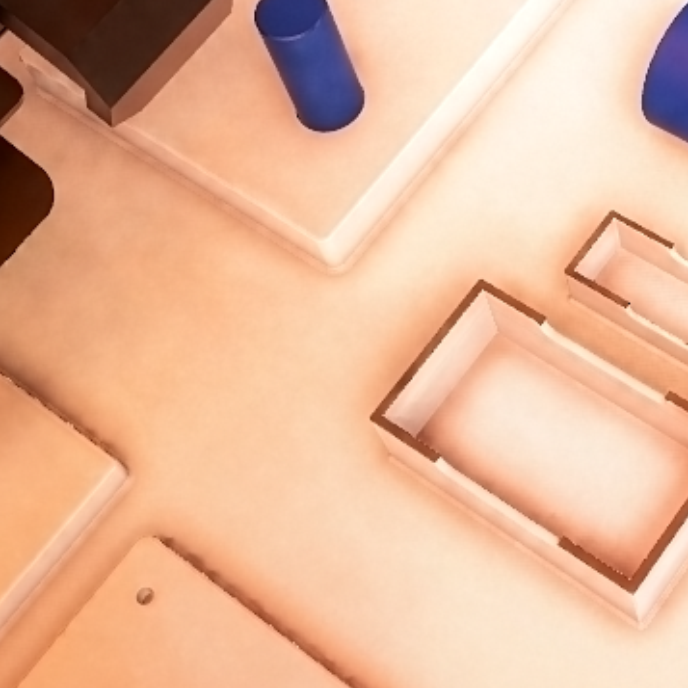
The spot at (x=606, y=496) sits 12.8 inches from the camera.
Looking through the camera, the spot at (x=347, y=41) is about 14.8 inches away.
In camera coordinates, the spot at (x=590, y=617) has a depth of 12.4 inches.
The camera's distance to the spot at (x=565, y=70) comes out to 14.7 inches.
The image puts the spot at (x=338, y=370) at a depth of 13.9 inches.
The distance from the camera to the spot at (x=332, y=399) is 13.8 inches.
